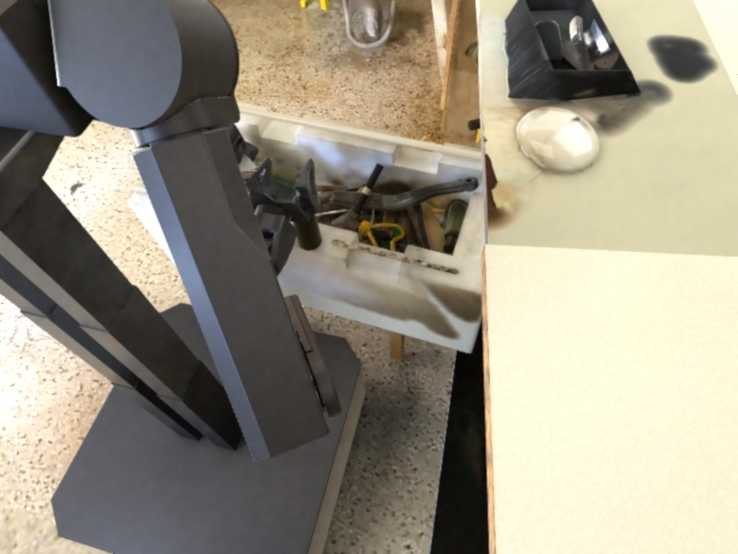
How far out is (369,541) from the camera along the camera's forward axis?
1.274 meters

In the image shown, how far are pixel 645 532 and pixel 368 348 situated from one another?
3.703 ft

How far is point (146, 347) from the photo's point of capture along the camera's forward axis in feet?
2.451

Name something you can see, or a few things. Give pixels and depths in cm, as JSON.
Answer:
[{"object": "dark gray wrench", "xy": [471, 184], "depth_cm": 103.5}, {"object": "black open-topped box", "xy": [546, 32], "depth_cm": 86.1}, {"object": "white oval dome", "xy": [567, 143], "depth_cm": 72.0}, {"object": "mottled beige flat strip", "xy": [430, 264], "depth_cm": 92.0}]

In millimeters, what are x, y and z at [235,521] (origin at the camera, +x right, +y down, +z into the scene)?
(-291, 535, 1089)

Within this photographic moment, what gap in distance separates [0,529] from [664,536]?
5.213ft

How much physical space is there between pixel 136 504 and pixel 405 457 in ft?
2.214

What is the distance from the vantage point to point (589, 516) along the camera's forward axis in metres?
0.476

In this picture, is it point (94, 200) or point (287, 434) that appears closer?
point (287, 434)

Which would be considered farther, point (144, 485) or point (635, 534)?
point (144, 485)

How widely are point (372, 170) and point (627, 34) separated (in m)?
0.559

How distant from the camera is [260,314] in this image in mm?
475

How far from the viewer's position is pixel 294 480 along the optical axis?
1130mm

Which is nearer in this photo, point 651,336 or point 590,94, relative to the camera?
point 651,336

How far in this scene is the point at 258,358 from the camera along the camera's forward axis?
1.588 feet

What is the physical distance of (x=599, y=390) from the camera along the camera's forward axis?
54.2 cm

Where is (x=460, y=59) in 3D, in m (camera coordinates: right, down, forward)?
(0.327, -0.776, 1.775)

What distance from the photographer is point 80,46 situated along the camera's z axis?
410 millimetres
